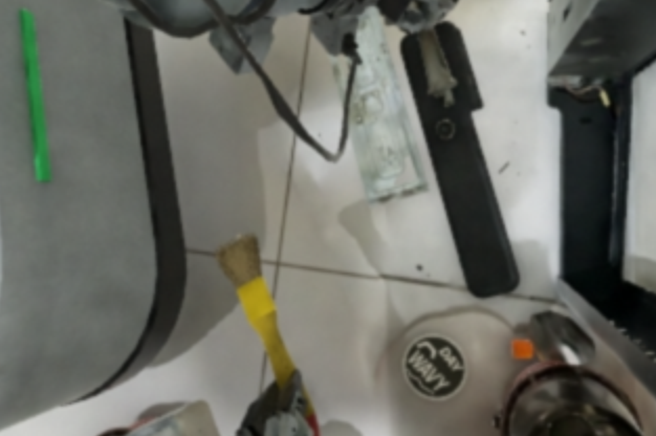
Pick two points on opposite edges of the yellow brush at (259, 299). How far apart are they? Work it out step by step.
Real span: about 12.8 cm
Edges: (230, 240), (294, 368)
Apparent span = sqrt((294 - 230)^2 + (368 - 240)^2) = 143 px
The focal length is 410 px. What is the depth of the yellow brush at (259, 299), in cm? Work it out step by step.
Depth = focal length * real span / apparent span = 410 * 12.8 / 143 = 36.7 cm
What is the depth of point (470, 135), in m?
0.493
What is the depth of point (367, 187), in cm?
51.5
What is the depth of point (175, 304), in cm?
47.9
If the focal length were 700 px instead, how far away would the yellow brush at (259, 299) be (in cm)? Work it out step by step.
Depth = focal length * real span / apparent span = 700 * 12.8 / 143 = 62.7 cm
